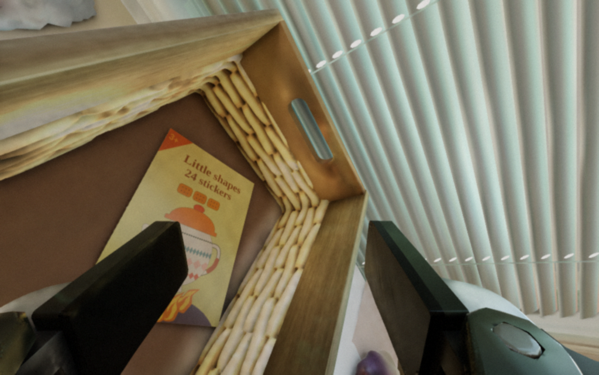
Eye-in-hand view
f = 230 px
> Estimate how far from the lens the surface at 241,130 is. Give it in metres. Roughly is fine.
Its depth is about 0.25 m.
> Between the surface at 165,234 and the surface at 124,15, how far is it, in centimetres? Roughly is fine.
Approximately 33 cm.
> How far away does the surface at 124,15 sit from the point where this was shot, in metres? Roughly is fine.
Close to 0.26 m.
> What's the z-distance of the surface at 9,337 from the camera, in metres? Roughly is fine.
The camera is 0.03 m from the surface at 9,337.
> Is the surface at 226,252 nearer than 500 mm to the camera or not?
yes
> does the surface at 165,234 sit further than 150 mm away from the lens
no
